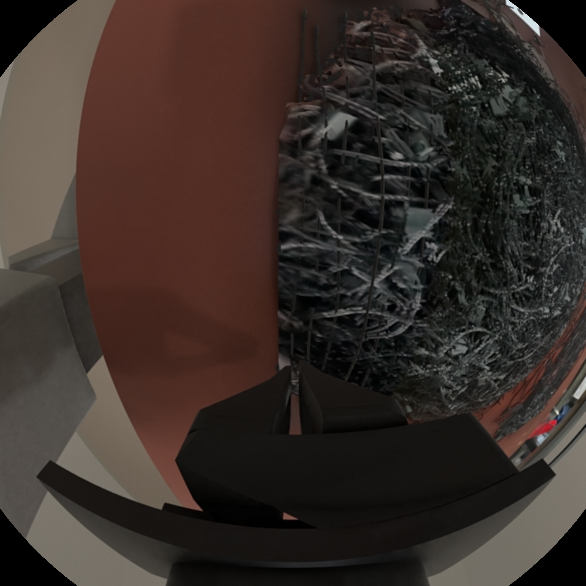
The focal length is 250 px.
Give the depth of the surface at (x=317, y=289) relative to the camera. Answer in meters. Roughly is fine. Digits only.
0.11
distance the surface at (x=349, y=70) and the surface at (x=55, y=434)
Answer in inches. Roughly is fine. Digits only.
14
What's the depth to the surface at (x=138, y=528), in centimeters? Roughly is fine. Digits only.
2
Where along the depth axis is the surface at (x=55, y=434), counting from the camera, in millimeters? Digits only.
138
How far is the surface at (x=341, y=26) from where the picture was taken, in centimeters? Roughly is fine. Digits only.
7
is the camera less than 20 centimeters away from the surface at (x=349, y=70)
Yes.
